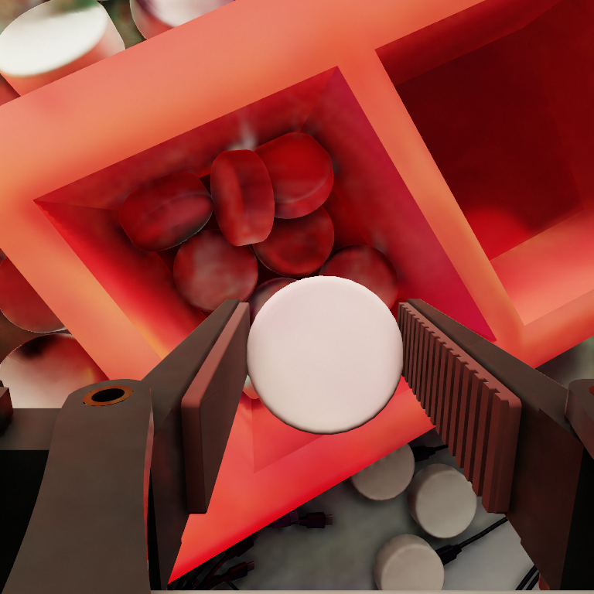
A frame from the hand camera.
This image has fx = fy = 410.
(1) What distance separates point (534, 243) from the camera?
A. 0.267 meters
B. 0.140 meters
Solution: A
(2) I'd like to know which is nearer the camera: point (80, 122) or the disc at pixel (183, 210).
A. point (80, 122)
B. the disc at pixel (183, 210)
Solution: A
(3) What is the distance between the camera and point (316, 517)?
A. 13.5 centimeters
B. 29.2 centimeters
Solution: B
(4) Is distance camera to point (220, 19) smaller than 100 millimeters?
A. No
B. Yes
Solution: A
